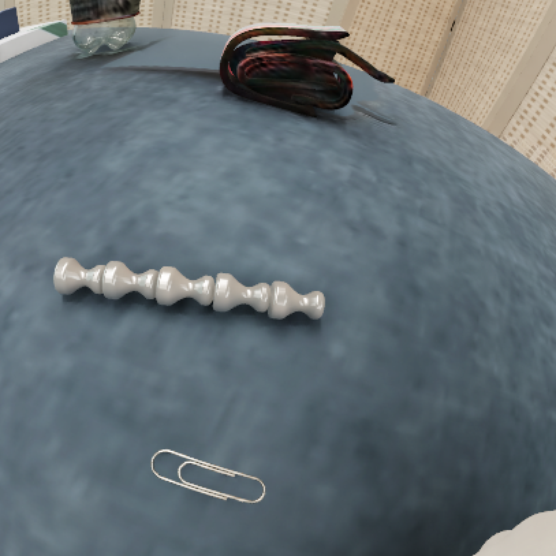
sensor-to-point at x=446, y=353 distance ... 10 centimeters
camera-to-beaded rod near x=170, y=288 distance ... 9 centimeters
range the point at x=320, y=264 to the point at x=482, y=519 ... 10 centimeters
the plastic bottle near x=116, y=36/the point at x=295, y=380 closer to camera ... The point at x=295, y=380
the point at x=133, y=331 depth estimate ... 9 centimeters
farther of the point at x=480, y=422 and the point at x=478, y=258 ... The point at x=478, y=258
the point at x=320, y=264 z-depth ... 12 centimeters
